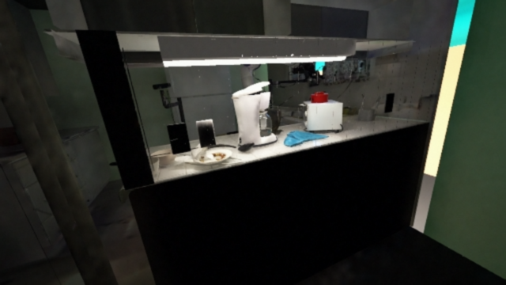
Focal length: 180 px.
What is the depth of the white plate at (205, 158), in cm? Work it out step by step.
Real span ≈ 18.8 cm
Opposite edges: (192, 160), (231, 152)
Apparent span = √((231 − 192)² + (160 − 152)²) = 40 px
Distance = focal length × real span ÷ apparent span = 180 × 18.8 ÷ 40 = 84.6 cm
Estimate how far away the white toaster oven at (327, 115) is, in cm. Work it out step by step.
Real span ≈ 27.4 cm
Opposite edges: (303, 116), (342, 115)
Apparent span = √((342 − 303)² + (116 − 115)²) = 39 px
Distance = focal length × real span ÷ apparent span = 180 × 27.4 ÷ 39 = 126.5 cm
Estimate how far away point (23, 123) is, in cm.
47.5
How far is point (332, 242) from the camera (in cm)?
124.0
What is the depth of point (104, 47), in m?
0.56
